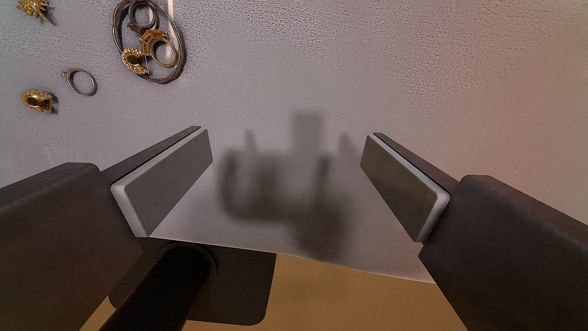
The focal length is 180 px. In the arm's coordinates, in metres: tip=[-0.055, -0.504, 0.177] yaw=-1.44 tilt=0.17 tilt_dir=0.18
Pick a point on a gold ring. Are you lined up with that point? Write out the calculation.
Gold ring: pixel (149, 38)
Going straight down, the gripper lands at: (289, 128)
Error right in the picture ~ -0.106 m
Error up in the picture ~ 0.063 m
Picture right, in the arm's axes = (cos(yaw), sin(yaw)) = (cos(-1.44), sin(-1.44)) = (0.130, -0.991)
Picture up, in the arm's axes = (-sin(yaw), cos(yaw)) = (0.991, 0.130)
Move = error right * picture right + error up * picture up = -0.106 * (0.130, -0.991) + 0.063 * (0.991, 0.130) = (0.049, 0.113) m
New position = tip + move = (-0.055, -0.504) + (0.049, 0.113) = (-0.006, -0.391) m
Distance to move = sqrt(0.049**2 + 0.113**2) = 0.123 m
Lined up (within 0.02 m)? 0.123 >= 0.02, so no
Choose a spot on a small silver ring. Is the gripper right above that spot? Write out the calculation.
Small silver ring: pixel (67, 76)
Going straight down, the gripper lands at: (289, 128)
Error right in the picture ~ -0.182 m
Error up in the picture ~ 0.036 m
Picture right, in the arm's axes = (cos(yaw), sin(yaw)) = (cos(-1.44), sin(-1.44)) = (0.130, -0.991)
Picture up, in the arm's axes = (-sin(yaw), cos(yaw)) = (0.991, 0.130)
Move = error right * picture right + error up * picture up = -0.182 * (0.130, -0.991) + 0.036 * (0.991, 0.130) = (0.012, 0.185) m
New position = tip + move = (-0.055, -0.504) + (0.012, 0.185) = (-0.043, -0.319) m
Distance to move = sqrt(0.012**2 + 0.185**2) = 0.185 m
Lined up (within 0.02 m)? 0.185 >= 0.02, so no
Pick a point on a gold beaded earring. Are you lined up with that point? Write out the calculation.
Gold beaded earring: pixel (131, 52)
Going straight down, the gripper lands at: (289, 128)
Error right in the picture ~ -0.120 m
Error up in the picture ~ 0.053 m
Picture right, in the arm's axes = (cos(yaw), sin(yaw)) = (cos(-1.44), sin(-1.44)) = (0.130, -0.991)
Picture up, in the arm's axes = (-sin(yaw), cos(yaw)) = (0.991, 0.130)
Move = error right * picture right + error up * picture up = -0.120 * (0.130, -0.991) + 0.053 * (0.991, 0.130) = (0.037, 0.126) m
New position = tip + move = (-0.055, -0.504) + (0.037, 0.126) = (-0.018, -0.378) m
Distance to move = sqrt(0.037**2 + 0.126**2) = 0.131 m
Lined up (within 0.02 m)? 0.131 >= 0.02, so no
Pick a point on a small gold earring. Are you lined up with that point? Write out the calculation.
Small gold earring: pixel (32, 102)
Going straight down, the gripper lands at: (289, 128)
Error right in the picture ~ -0.215 m
Error up in the picture ~ 0.014 m
Picture right, in the arm's axes = (cos(yaw), sin(yaw)) = (cos(-1.44), sin(-1.44)) = (0.130, -0.991)
Picture up, in the arm's axes = (-sin(yaw), cos(yaw)) = (0.991, 0.130)
Move = error right * picture right + error up * picture up = -0.215 * (0.130, -0.991) + 0.014 * (0.991, 0.130) = (-0.014, 0.215) m
New position = tip + move = (-0.055, -0.504) + (-0.014, 0.215) = (-0.069, -0.289) m
Distance to move = sqrt((-0.014)**2 + 0.215**2) = 0.215 m
Lined up (within 0.02 m)? 0.215 >= 0.02, so no
